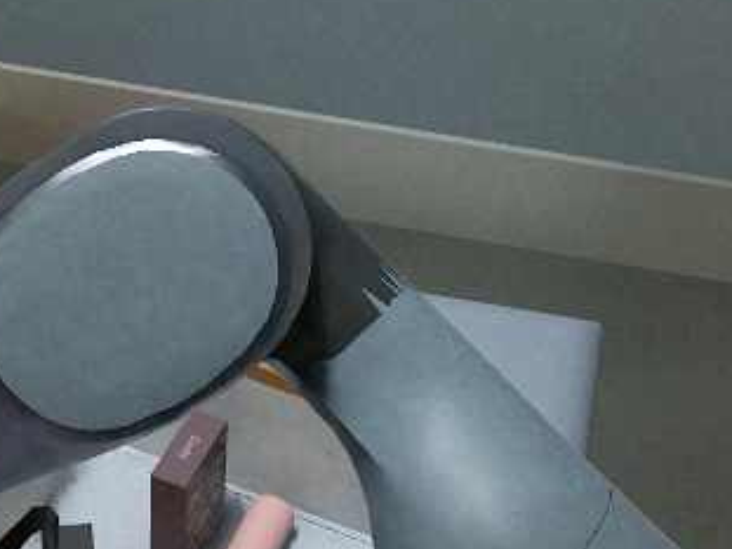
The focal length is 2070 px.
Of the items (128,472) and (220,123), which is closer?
(220,123)

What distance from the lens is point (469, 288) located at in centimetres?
205.9

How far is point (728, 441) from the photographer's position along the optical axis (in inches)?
75.87

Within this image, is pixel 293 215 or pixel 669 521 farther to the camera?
pixel 669 521

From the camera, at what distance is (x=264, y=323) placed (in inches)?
24.50

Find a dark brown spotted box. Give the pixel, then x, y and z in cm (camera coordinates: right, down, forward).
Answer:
(191,453), at (-9.8, 10.0, 116.0)

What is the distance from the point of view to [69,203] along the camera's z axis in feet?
2.017

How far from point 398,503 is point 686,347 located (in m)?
1.382

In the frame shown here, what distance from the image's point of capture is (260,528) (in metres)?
1.205

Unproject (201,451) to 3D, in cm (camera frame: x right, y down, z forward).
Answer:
(-9.2, 9.9, 116.1)

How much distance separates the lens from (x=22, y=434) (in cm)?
63.1

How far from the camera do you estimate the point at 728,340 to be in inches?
79.91

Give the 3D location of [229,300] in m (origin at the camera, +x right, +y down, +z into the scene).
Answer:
(-0.041, 0.008, 0.619)

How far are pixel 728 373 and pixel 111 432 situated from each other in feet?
4.711

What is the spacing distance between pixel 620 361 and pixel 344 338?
1.349 meters

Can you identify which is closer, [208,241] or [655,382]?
[208,241]

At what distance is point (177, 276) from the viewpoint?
2.024 feet

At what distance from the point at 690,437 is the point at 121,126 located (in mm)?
1361
